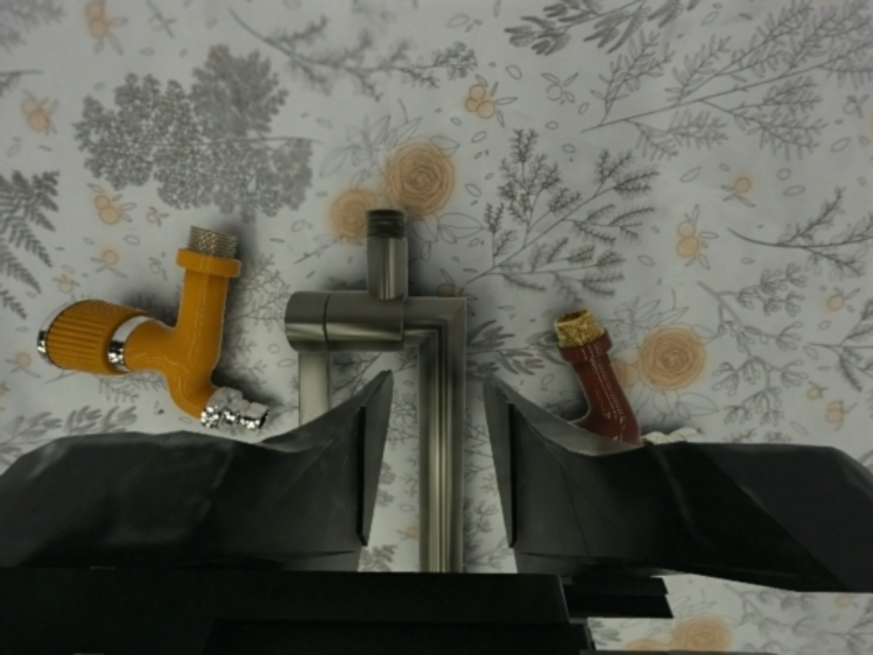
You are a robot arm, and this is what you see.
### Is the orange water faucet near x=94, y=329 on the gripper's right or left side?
left

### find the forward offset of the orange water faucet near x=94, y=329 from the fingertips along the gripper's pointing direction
about 1.4 cm

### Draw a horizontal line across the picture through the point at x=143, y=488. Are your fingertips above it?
yes

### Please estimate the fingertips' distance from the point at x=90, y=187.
about 22.5 cm

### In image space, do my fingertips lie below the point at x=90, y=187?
yes

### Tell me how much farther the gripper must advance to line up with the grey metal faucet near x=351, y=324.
about 1.7 cm

